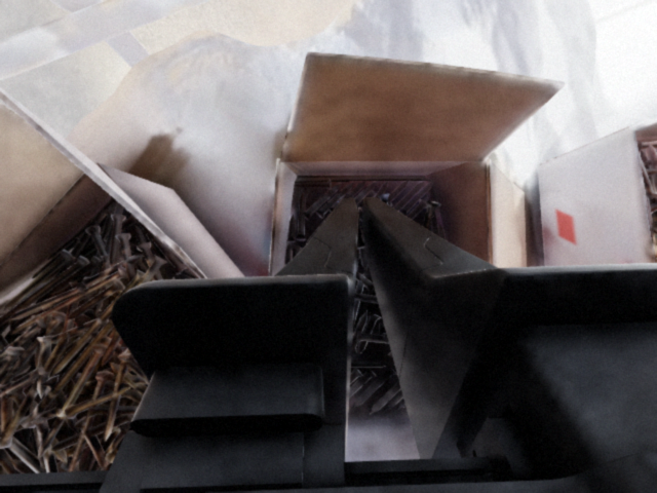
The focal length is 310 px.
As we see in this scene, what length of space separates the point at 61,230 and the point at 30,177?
22 mm

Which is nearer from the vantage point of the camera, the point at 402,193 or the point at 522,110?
the point at 522,110

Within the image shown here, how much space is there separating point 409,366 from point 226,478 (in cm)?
4.7

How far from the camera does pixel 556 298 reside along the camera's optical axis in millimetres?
38

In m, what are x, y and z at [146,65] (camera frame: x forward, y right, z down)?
(0.164, -0.095, -0.095)

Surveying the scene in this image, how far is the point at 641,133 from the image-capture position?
0.401 feet

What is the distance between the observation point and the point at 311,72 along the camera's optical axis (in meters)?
0.08

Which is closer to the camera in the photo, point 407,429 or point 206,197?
point 407,429

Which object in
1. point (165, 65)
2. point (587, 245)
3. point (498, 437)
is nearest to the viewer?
point (498, 437)

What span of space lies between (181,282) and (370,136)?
0.09m

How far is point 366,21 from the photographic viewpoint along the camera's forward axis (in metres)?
0.17

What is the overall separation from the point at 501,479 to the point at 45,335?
0.470 ft

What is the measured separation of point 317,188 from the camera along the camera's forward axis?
0.16 m

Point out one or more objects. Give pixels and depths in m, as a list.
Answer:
- cardboard box (334, 100): 0.091 m

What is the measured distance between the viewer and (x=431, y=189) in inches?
6.09

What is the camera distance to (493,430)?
0.04 meters

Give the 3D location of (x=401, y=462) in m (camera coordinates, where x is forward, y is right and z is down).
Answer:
(0.043, 0.010, 0.030)

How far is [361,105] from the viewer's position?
92 millimetres
